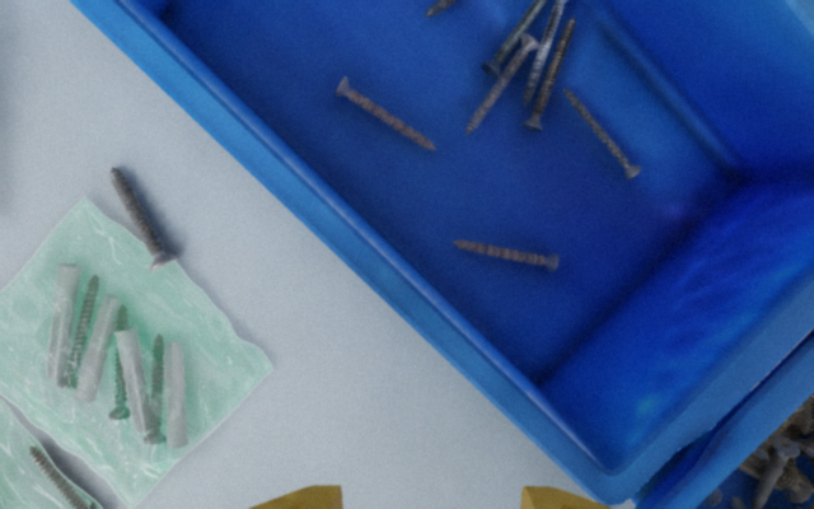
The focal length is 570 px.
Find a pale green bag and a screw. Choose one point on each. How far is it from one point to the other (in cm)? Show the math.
Pale green bag: pixel (122, 332), depth: about 14.7 cm
Screw: pixel (782, 454), depth: about 15.8 cm
Offset across the image: about 18.2 cm
Depth offset = 15.8 - 14.7 = 1.1 cm
Total distance = sqrt(offset across the image^2 + depth offset^2) = sqrt(18.2^2 + 1.1^2) = 18.2 cm
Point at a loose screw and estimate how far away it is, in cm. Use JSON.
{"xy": [154, 251], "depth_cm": 14.8}
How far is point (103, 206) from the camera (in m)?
0.150
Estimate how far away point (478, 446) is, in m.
0.170
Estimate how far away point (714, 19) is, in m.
0.123
